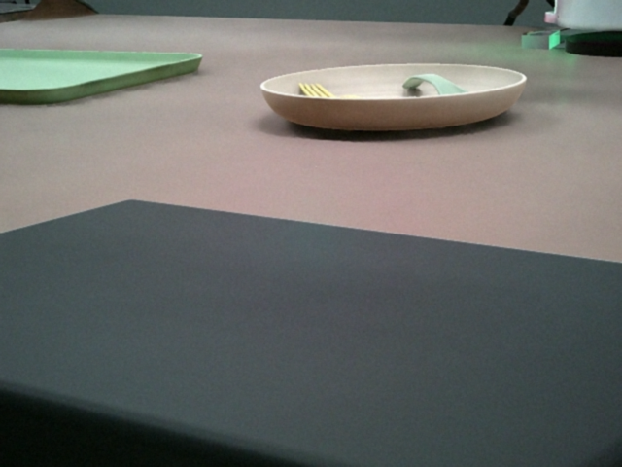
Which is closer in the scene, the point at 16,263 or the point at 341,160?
the point at 16,263

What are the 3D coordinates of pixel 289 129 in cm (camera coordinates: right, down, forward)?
(-1.6, -7.6, 114.9)

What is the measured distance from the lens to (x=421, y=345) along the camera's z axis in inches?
11.60

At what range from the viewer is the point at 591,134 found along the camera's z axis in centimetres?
108.0

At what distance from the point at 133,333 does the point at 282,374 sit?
0.138ft

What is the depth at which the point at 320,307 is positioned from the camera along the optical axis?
32.3 centimetres

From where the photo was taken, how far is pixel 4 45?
1847 millimetres

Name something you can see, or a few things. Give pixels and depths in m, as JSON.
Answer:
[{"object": "green tray", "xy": [77, 71], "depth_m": 1.518}, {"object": "light green spoon", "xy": [441, 85], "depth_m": 1.186}]

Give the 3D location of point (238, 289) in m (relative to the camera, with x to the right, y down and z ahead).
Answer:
(-0.016, 0.012, 0.340)

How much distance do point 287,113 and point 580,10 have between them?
507mm

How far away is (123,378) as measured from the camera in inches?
11.09

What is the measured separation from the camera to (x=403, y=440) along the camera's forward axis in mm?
246

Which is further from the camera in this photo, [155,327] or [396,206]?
[396,206]

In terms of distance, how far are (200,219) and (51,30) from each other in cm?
164.9

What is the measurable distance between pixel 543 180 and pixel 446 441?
69.6 cm

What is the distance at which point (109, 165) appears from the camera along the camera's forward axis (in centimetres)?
102.9

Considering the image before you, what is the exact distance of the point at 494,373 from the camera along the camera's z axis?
0.909 ft

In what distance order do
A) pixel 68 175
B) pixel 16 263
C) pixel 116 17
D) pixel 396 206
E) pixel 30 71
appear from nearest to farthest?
pixel 16 263, pixel 396 206, pixel 68 175, pixel 30 71, pixel 116 17
